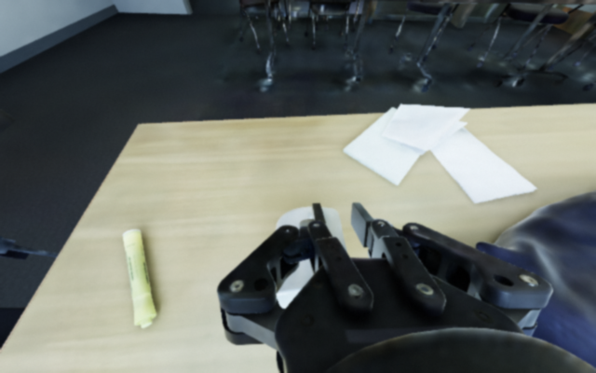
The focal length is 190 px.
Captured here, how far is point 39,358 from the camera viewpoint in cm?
19.2

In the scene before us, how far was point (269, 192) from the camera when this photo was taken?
310 millimetres

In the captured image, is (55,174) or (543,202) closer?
(543,202)

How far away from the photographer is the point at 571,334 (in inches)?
6.18

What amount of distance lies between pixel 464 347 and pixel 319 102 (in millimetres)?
1917

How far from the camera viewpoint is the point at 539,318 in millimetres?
166

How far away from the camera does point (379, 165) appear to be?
0.336 metres

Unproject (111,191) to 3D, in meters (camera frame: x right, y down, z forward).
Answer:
(-0.307, 0.008, 0.307)

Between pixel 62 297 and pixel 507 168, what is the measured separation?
0.685m

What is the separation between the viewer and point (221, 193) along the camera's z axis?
12.11 inches

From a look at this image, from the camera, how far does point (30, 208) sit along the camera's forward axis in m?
1.094

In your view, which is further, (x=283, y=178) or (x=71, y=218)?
(x=71, y=218)

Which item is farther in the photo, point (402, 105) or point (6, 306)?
point (6, 306)

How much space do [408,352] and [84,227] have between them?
40.9cm

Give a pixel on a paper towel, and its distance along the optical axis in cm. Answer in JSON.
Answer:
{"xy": [416, 127], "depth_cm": 36.4}

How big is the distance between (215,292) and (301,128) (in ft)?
1.079

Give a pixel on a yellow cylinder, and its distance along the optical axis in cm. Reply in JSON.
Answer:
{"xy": [142, 280], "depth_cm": 22.0}

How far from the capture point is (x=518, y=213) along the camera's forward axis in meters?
0.295

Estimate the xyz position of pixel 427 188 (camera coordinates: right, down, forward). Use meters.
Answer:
(0.222, 0.004, 0.319)
